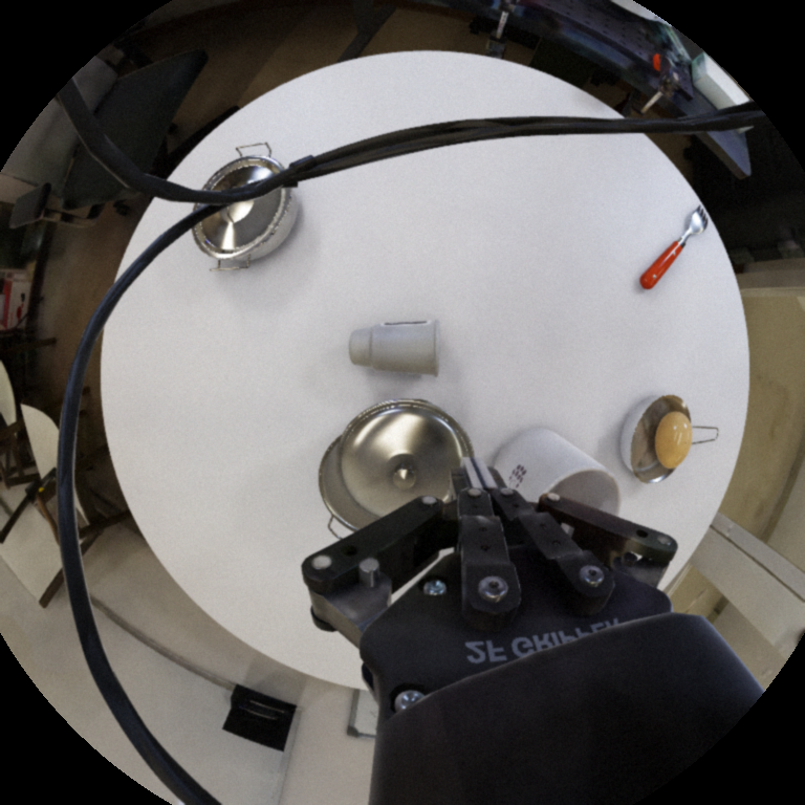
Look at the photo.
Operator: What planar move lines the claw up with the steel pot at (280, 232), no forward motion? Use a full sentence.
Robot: The sideways and vertical offset from the gripper's axis to the steel pot at (280, 232) is 14.1 cm to the left and 16.1 cm up.
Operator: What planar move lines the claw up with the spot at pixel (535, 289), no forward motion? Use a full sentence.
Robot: The sideways and vertical offset from the gripper's axis to the spot at pixel (535, 289) is 8.1 cm to the right and 11.3 cm up.
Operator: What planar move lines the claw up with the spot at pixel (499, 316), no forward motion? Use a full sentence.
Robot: The sideways and vertical offset from the gripper's axis to the spot at pixel (499, 316) is 4.7 cm to the right and 8.7 cm up.
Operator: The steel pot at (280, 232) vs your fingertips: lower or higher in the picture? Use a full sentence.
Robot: The steel pot at (280, 232) is higher in the picture.
